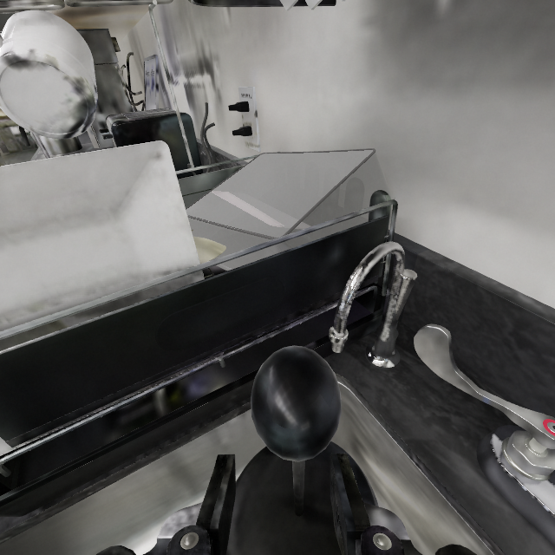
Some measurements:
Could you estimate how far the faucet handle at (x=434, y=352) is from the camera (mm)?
Approximately 238 mm.
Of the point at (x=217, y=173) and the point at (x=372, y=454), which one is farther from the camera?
Farther: the point at (x=217, y=173)
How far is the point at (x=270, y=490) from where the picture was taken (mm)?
Roughly 174 mm.
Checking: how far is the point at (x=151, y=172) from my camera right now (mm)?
I'd say 178 mm.
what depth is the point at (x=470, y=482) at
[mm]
Maybe 237 mm.
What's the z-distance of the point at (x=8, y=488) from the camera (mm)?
Roughly 228 mm from the viewpoint.
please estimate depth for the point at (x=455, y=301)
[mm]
303 mm.
